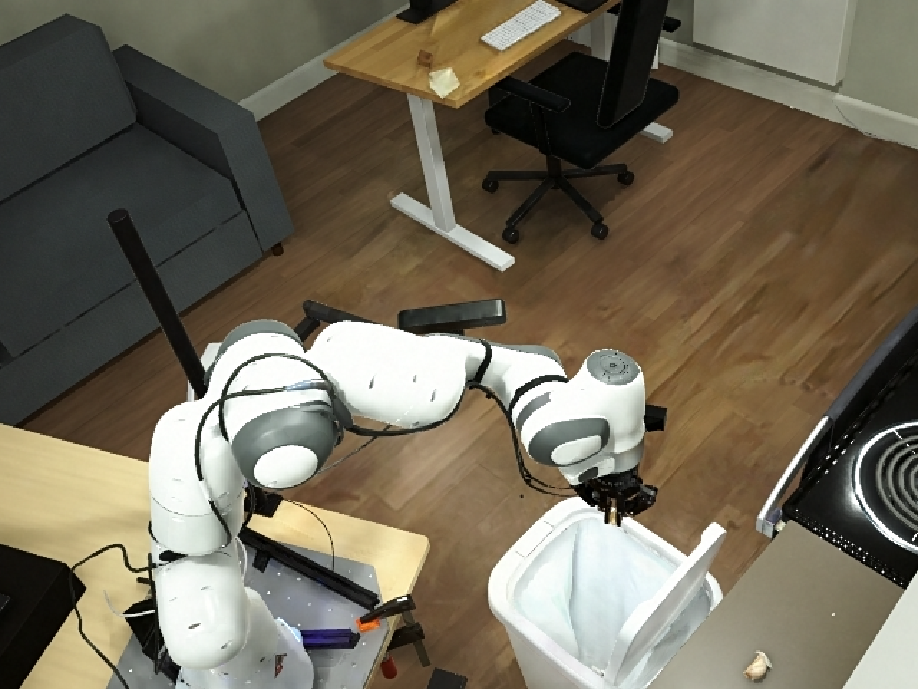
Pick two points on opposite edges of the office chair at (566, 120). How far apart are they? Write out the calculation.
Real size ~ 53.6 cm
Endpoints: (484, 119), (652, 123)
Size in pixels = sqrt((652 - 484)**2 + (123 - 119)**2) = 168 px
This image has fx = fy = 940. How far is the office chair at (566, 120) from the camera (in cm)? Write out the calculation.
Distance = focal length * real size / size in pixels = 940 * 53.6 / 168 = 299.9 cm
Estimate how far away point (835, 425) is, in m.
1.588
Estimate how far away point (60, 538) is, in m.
1.794
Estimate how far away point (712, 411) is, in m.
2.690
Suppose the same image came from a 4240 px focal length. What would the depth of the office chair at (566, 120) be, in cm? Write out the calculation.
Distance = focal length * real size / size in pixels = 4240 * 53.6 / 168 = 1352.8 cm
